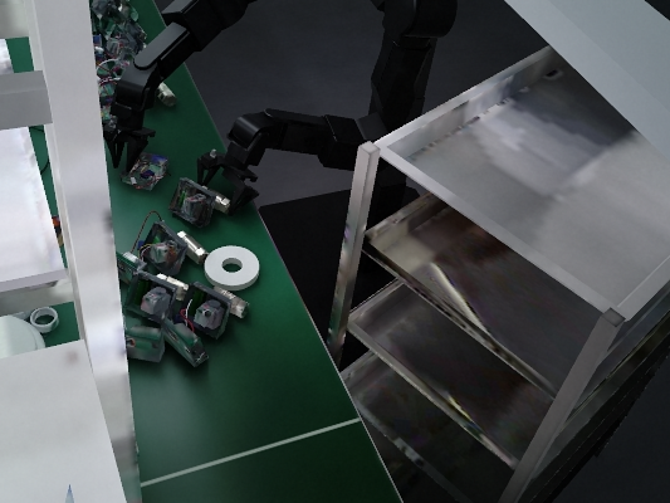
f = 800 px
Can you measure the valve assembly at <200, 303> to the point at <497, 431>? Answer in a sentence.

The distance is about 2 ft.

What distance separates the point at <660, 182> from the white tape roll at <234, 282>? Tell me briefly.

Best guess: 3 ft.

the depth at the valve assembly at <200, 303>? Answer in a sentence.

The camera is 5 ft from the valve assembly at <200, 303>.

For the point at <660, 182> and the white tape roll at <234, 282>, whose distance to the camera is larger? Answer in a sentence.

That's the white tape roll at <234, 282>.

